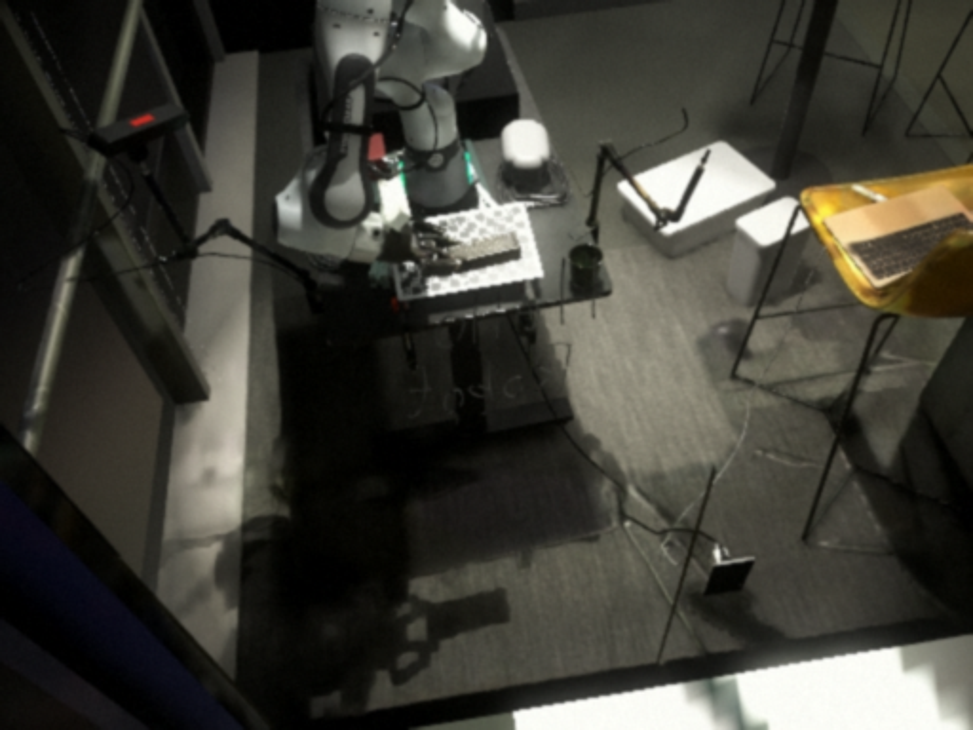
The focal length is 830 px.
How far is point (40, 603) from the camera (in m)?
1.21
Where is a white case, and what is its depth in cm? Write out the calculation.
Location: (525, 139)
Opposite edges: (501, 152), (549, 152)
Apparent span = 549 - 501 = 48 px
Actual span ~ 10.8 cm
Depth = focal length * actual span / apparent span = 830 * 10.8 / 48 = 186.8 cm
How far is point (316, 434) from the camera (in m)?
2.47
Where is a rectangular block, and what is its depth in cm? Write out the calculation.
Location: (508, 251)
Opposite edges: (465, 257), (520, 244)
Apparent span = sqrt((520 - 465)**2 + (257 - 244)**2) = 57 px
Actual span ~ 10.2 cm
Depth = focal length * actual span / apparent span = 830 * 10.2 / 57 = 148.5 cm
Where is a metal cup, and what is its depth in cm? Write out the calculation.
Location: (580, 276)
Opposite edges: (586, 243), (586, 288)
Apparent span = 288 - 243 = 45 px
Actual span ~ 9.4 cm
Depth = focal length * actual span / apparent span = 830 * 9.4 / 45 = 173.4 cm
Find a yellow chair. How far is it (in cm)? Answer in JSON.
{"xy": [951, 263], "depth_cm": 144.2}
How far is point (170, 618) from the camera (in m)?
1.42
